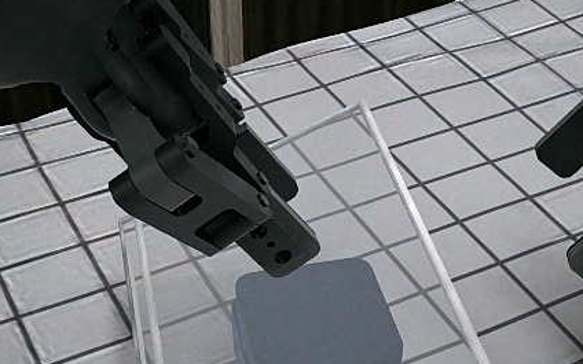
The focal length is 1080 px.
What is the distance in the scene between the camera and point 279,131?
0.662m

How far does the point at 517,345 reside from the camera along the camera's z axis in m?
0.518

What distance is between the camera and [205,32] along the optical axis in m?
1.443

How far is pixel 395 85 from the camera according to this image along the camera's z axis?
0.703 m

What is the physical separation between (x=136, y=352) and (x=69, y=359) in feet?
0.219

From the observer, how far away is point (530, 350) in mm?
516

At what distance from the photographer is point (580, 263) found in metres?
0.420

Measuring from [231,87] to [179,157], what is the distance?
404mm

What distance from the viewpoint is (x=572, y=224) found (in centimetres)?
59.1

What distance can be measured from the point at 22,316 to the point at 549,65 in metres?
0.387

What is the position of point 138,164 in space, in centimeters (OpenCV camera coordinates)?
(-4.3, -0.5, 30.6)

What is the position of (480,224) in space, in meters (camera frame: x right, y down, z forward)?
(0.104, 0.023, 0.591)

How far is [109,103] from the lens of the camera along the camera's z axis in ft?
1.042

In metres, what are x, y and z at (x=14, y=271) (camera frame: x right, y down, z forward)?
(-0.145, 0.047, 0.561)

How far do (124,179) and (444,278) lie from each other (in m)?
0.162

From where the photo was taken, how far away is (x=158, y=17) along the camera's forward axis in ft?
1.165

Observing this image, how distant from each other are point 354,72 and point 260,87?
64mm
